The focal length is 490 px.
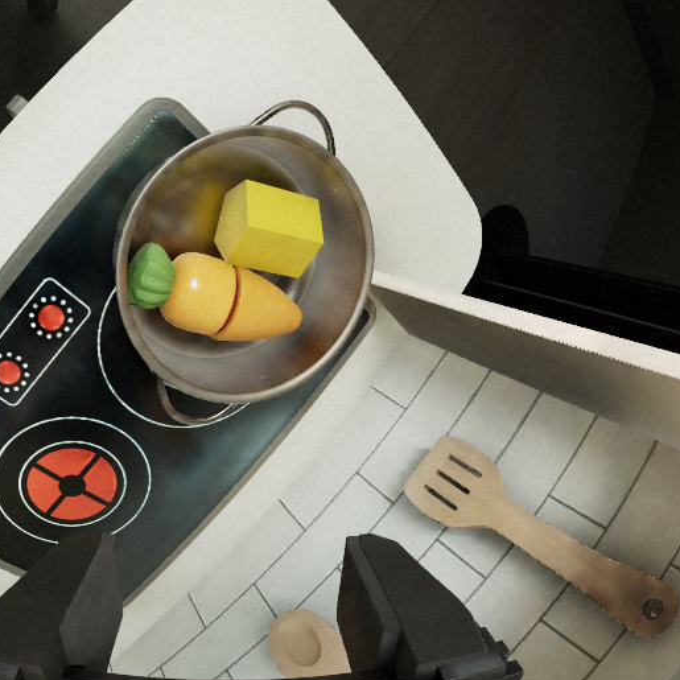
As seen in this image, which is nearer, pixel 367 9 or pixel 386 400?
pixel 386 400

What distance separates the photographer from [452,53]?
1002 millimetres

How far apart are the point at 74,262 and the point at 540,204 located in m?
1.398

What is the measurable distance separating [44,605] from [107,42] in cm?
22.5

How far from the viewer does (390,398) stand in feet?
1.075

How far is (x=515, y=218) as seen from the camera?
127.0 centimetres

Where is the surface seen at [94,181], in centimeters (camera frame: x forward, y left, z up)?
(19.7, 11.2, 7.1)

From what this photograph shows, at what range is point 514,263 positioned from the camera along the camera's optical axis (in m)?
1.205

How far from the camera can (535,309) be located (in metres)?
1.119

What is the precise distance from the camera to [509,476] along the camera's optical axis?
0.250m

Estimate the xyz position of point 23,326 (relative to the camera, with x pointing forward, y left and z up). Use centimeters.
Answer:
(19.9, 14.8, 0.0)

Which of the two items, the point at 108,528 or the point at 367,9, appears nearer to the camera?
the point at 108,528

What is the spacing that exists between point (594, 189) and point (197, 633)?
1.743 m

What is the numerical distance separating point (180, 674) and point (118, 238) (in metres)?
0.288

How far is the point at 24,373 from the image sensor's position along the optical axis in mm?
206

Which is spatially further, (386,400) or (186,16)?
(386,400)

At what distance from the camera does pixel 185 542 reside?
297mm
